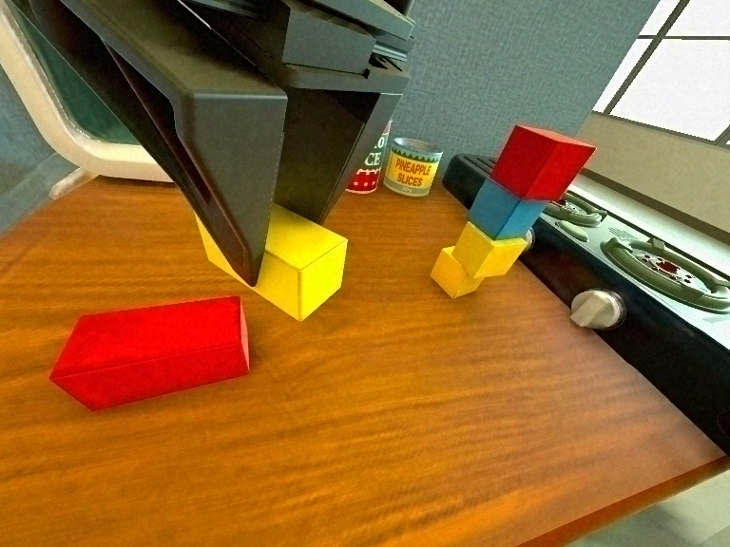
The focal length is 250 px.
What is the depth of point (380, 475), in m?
0.107
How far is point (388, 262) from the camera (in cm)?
22.0
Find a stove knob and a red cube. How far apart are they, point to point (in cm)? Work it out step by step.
Stove knob: at (600, 304), depth ≈ 18.3 cm
Red cube: at (525, 162), depth ≈ 13.3 cm
Offset in the image plane ≈ 11.9 cm
Depth offset = 18.3 - 13.3 = 5.0 cm
Total distance = sqrt(offset in the image plane^2 + depth offset^2) = sqrt(11.9^2 + 5.0^2) = 12.9 cm
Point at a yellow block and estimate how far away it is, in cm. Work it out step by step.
Position in the image: (500, 258)
Opposite edges: (459, 239), (511, 265)
Span in the image = sqrt((511 - 459)^2 + (265 - 239)^2) = 58 px
Physical span ≈ 4.0 cm
Depth = focal length * physical span / span in the image = 250 * 4.0 / 58 = 17.2 cm
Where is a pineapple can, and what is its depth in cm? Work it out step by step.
Position in the image: (400, 178)
Opposite edges: (387, 163), (434, 174)
Span in the image = sqrt((434 - 387)^2 + (174 - 163)^2) = 48 px
Physical span ≈ 6.1 cm
Depth = focal length * physical span / span in the image = 250 * 6.1 / 48 = 31.8 cm
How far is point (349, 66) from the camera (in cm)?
6.0
